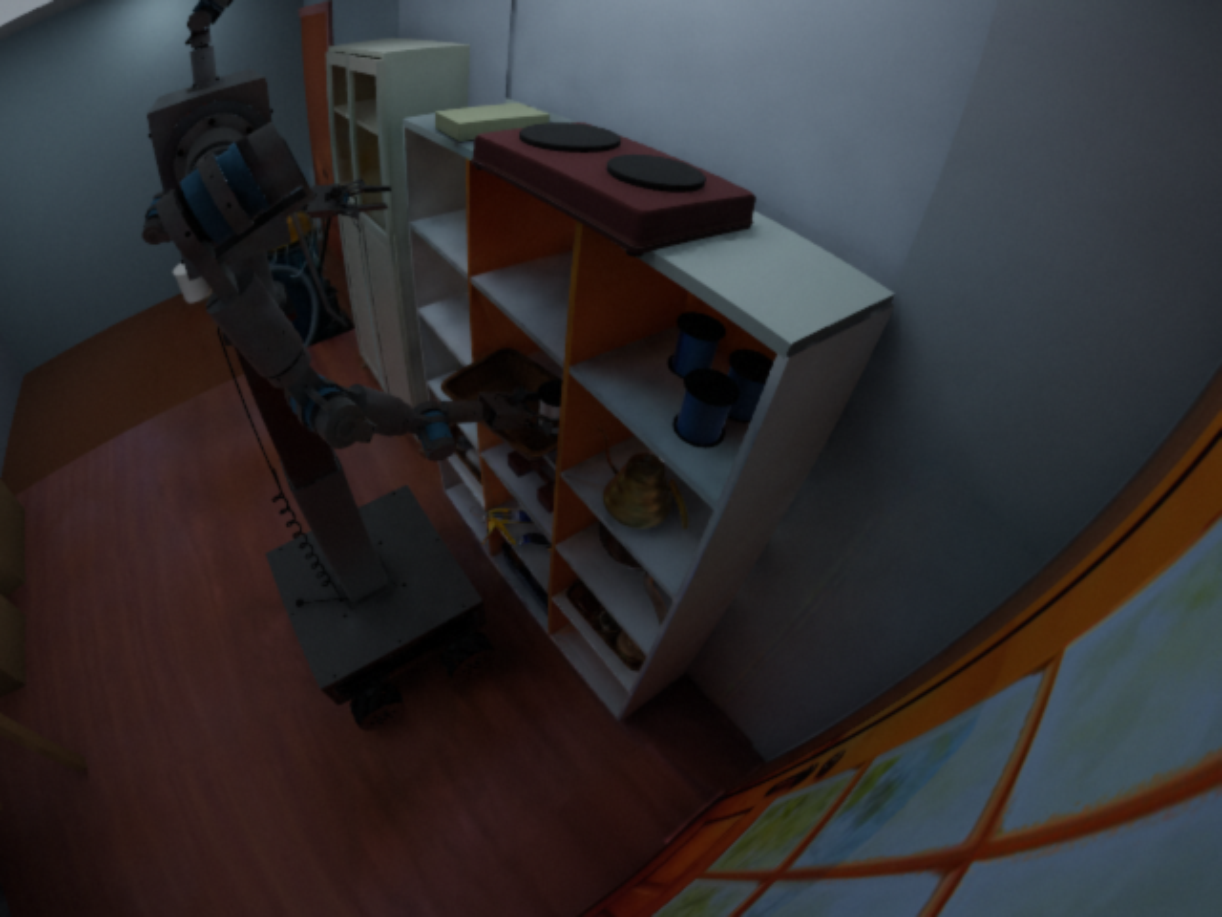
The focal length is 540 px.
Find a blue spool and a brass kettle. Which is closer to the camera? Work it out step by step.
Blue spool: pixel (711, 402), depth ≈ 81.5 cm
Brass kettle: pixel (619, 495), depth ≈ 110.4 cm
Comparison: 81.5 < 110.4
Closer to the camera: blue spool
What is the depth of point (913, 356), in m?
0.749
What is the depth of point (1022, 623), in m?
0.497
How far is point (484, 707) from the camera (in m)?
1.668
